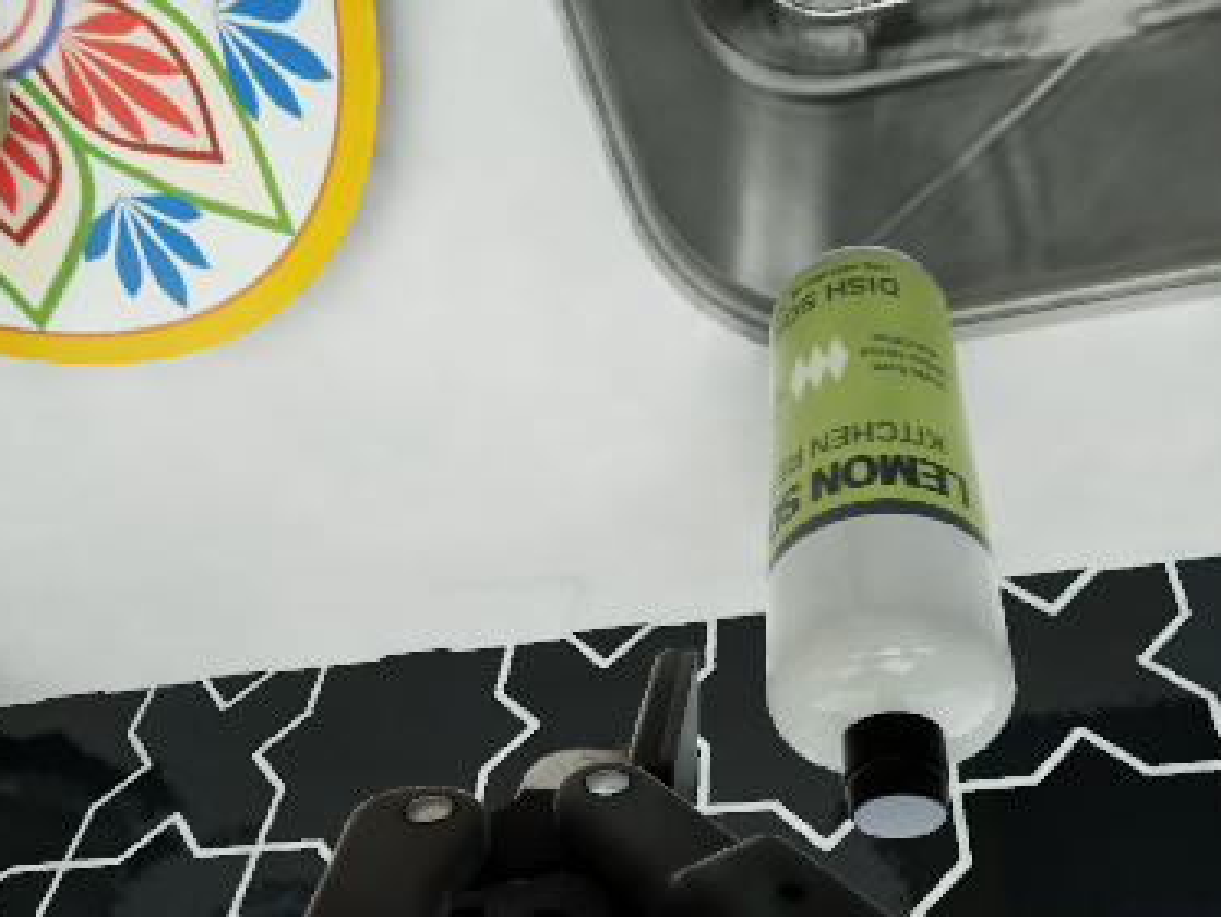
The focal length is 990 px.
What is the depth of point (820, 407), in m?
0.281
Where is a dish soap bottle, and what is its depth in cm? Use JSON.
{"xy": [895, 404], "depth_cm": 27.5}
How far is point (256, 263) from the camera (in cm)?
32.4
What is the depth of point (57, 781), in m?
0.519
